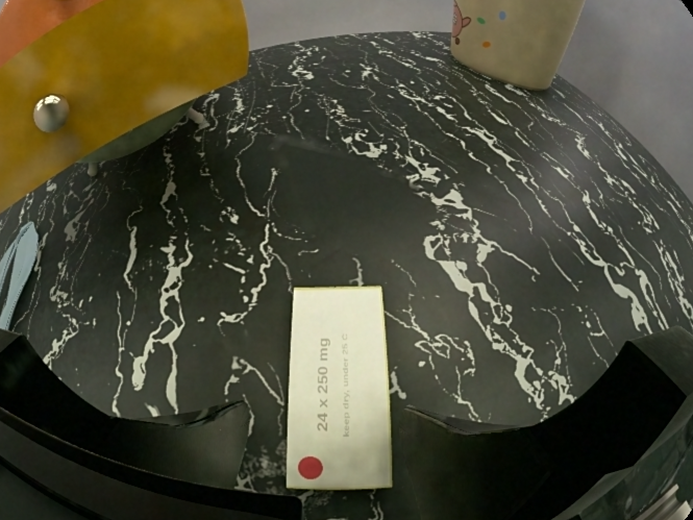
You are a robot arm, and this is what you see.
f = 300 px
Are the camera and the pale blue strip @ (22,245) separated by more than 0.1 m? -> Yep
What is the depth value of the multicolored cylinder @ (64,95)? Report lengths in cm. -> 9 cm
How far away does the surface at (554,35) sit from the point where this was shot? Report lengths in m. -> 0.28 m
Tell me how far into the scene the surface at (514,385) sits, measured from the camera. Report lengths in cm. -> 15 cm
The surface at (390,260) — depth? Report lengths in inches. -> 8 in
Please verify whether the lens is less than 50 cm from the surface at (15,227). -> Yep
